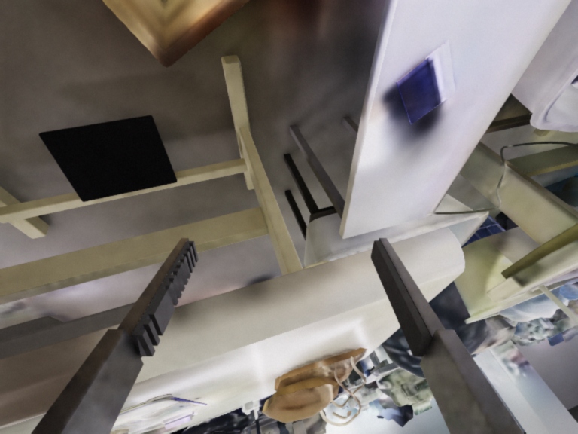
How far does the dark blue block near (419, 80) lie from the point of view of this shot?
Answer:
384 mm.
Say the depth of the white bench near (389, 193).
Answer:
584 mm.
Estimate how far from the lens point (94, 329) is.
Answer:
333 mm.
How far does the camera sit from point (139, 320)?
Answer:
87 mm.
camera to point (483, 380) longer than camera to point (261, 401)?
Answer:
No.
